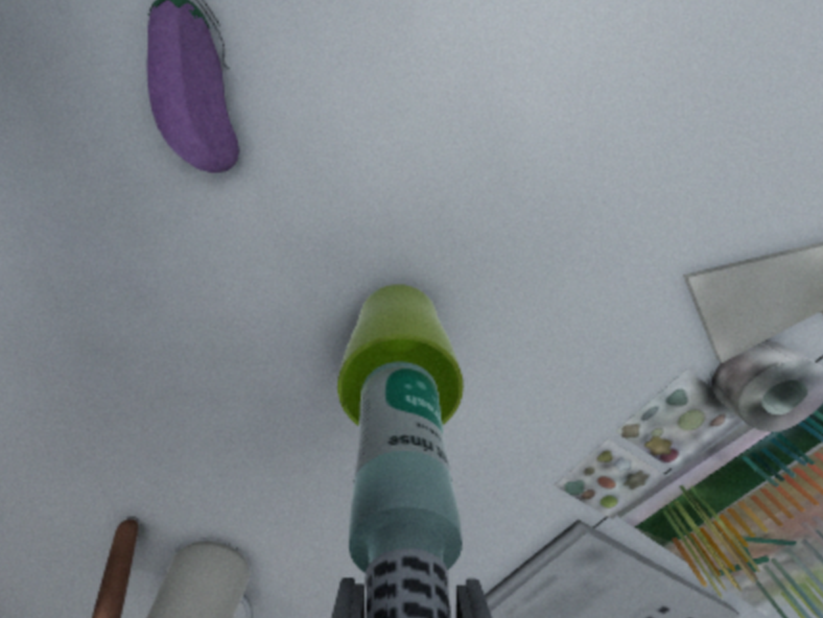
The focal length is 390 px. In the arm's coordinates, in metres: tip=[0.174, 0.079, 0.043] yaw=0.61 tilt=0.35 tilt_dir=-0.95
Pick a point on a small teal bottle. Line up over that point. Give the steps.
Small teal bottle: at (386, 519)
Going straight down, the gripper lands at: (408, 577)
Offset right in the picture ≈ -0.008 m
Offset up in the picture ≈ 0.017 m
Picture right, in the arm's axes = (cos(yaw), sin(yaw)) = (cos(0.61), sin(0.61)) = (0.820, 0.573)
Picture up, in the arm's axes = (-sin(yaw), cos(yaw)) = (-0.573, 0.820)
Move = offset right × picture right + offset up × picture up = -0.008 × (0.820, 0.573) + 0.017 × (-0.573, 0.820) = (-0.016, 0.009) m
Target = tip + move = (0.174, 0.079) + (-0.016, 0.009) = (0.158, 0.088) m
Distance to move = √((-0.016)² + 0.009²) = 0.018 m
Lined up before the move (within 0.02 m)? 0.018 < 0.02, so yes
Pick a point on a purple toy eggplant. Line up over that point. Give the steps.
Purple toy eggplant: at (181, 104)
Going straight down, the gripper lands at: (408, 577)
Offset right in the picture ≈ -0.122 m
Offset up in the picture ≈ 0.151 m
Picture right, in the arm's axes = (cos(yaw), sin(yaw)) = (cos(0.61), sin(0.61)) = (0.820, 0.573)
Picture up, in the arm's axes = (-sin(yaw), cos(yaw)) = (-0.573, 0.820)
Move = offset right × picture right + offset up × picture up = -0.122 × (0.820, 0.573) + 0.151 × (-0.573, 0.820) = (-0.187, 0.054) m
Target = tip + move = (0.174, 0.079) + (-0.187, 0.054) = (-0.013, 0.133) m
Distance to move = √((-0.187)² + 0.054²) = 0.195 m
Lined up before the move (within 0.02 m)? 0.195 ≥ 0.02, so no
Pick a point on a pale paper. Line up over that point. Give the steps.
Pale paper: at (733, 317)
Going straight down, the gripper lands at: (408, 577)
Offset right in the picture ≈ 0.254 m
Offset up in the picture ≈ 0.006 m
Picture right, in the arm's axes = (cos(yaw), sin(yaw)) = (cos(0.61), sin(0.61)) = (0.820, 0.573)
Picture up, in the arm's axes = (-sin(yaw), cos(yaw)) = (-0.573, 0.820)
Move = offset right × picture right + offset up × picture up = 0.254 × (0.820, 0.573) + 0.006 × (-0.573, 0.820) = (0.205, 0.150) m
Target = tip + move = (0.174, 0.079) + (0.205, 0.150) = (0.379, 0.229) m
Distance to move = √(0.205² + 0.150²) = 0.254 m
Lined up before the move (within 0.02 m)? 0.254 ≥ 0.02, so no
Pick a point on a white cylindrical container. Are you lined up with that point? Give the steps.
White cylindrical container: at (192, 599)
Going straight down, the gripper lands at: (408, 577)
Offset right in the picture ≈ -0.184 m
Offset up in the picture ≈ -0.255 m
Picture right, in the arm's axes = (cos(yaw), sin(yaw)) = (cos(0.61), sin(0.61)) = (0.820, 0.573)
Picture up, in the arm's axes = (-sin(yaw), cos(yaw)) = (-0.573, 0.820)
Move = offset right × picture right + offset up × picture up = -0.184 × (0.820, 0.573) + (-0.255) × (-0.573, 0.820) = (-0.005, -0.315) m
Target = tip + move = (0.174, 0.079) + (-0.005, -0.315) = (0.169, -0.236) m
Distance to move = √((-0.005)² + (-0.315)²) = 0.315 m
Lined up (within 0.02 m)? 0.315 ≥ 0.02, so no
